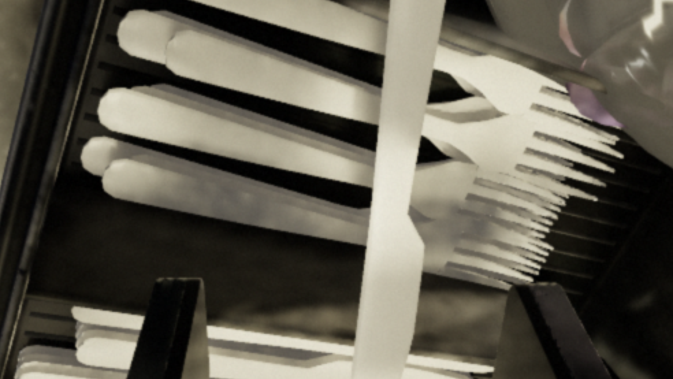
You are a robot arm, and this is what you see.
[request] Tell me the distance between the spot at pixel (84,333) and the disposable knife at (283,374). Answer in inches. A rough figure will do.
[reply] 3 inches
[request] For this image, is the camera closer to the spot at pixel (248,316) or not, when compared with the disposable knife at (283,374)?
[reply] yes
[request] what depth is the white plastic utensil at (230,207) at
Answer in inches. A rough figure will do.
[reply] 9 inches
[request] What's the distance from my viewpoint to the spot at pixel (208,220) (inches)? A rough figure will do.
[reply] 9 inches
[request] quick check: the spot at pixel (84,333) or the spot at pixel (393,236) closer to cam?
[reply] the spot at pixel (393,236)
